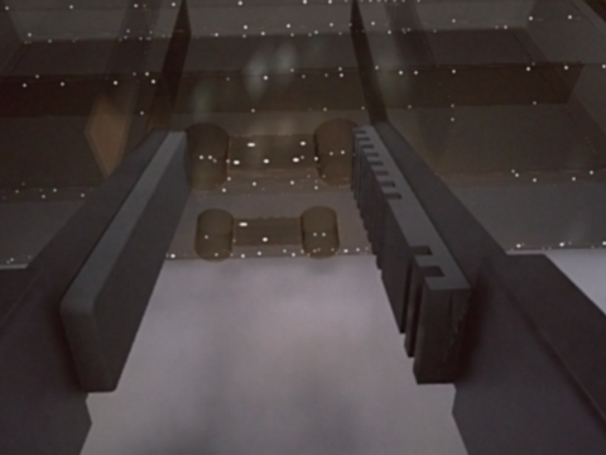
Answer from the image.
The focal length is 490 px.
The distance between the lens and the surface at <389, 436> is 107 millimetres.
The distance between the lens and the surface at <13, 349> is 37 millimetres.
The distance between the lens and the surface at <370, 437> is 107 millimetres.
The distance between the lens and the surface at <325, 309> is 128 millimetres.
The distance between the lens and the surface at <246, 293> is 131 millimetres.
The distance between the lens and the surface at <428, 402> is 112 millimetres.
